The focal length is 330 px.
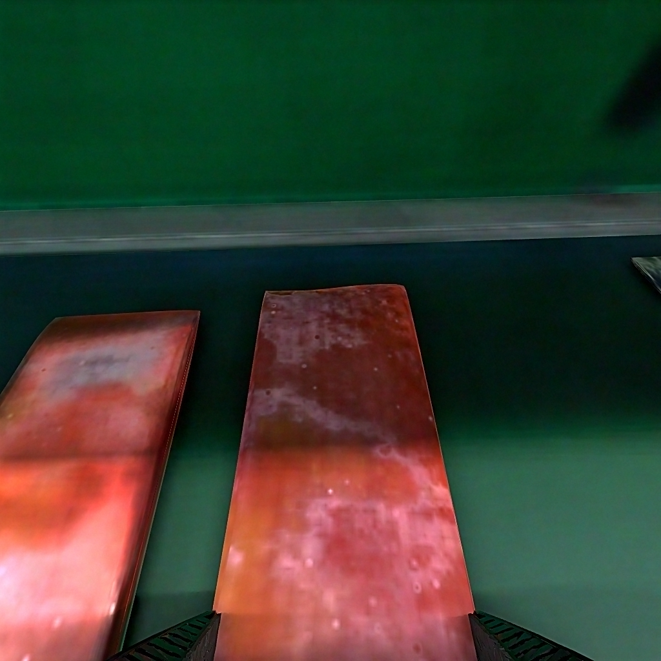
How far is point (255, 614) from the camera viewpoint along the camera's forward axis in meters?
0.108

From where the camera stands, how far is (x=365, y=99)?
234 mm

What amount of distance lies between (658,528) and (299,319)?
185 millimetres

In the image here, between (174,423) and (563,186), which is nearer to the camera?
(174,423)

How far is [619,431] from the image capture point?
0.549 feet

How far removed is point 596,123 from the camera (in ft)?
0.834

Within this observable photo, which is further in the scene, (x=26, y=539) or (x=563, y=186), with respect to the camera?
(x=563, y=186)

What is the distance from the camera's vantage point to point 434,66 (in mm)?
221

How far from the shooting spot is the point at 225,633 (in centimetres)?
10.5

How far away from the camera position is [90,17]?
19.5 cm

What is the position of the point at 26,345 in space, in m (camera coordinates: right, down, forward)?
(-0.183, 0.009, 0.202)

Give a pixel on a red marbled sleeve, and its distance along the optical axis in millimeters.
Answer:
(320, 528), 123 millimeters

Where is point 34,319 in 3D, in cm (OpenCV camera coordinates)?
(-19.0, -0.7, 21.5)

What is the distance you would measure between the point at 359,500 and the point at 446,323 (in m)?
0.124

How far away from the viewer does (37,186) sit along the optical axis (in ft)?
0.891

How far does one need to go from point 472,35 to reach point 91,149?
276mm

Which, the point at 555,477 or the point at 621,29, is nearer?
the point at 555,477

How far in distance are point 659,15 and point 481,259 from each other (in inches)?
6.82
